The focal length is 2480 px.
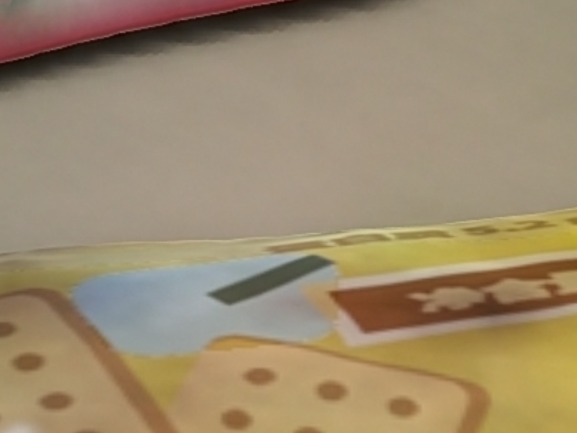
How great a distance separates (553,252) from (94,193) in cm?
7.1

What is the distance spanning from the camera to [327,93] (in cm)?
33.9

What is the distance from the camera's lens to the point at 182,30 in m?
0.352

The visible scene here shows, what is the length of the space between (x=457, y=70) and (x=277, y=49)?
0.025 meters

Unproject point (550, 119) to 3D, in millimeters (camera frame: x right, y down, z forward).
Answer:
(36, -13, 336)

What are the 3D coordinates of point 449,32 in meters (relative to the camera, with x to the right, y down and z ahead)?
(0.023, -0.027, 0.356)

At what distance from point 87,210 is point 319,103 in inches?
1.65

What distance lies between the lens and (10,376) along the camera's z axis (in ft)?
0.796

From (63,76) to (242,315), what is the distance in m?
0.095

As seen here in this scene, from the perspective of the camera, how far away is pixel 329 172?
0.321 meters

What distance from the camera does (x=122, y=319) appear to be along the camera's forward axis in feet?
0.824

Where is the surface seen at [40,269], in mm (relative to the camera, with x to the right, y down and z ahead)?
(-26, 6, 262)

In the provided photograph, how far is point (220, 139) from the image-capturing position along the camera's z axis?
0.327 metres

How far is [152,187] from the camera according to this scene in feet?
1.034

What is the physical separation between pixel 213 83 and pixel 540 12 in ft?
0.179

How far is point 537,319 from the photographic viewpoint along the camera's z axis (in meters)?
0.253

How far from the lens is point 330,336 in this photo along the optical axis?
24.8 centimetres
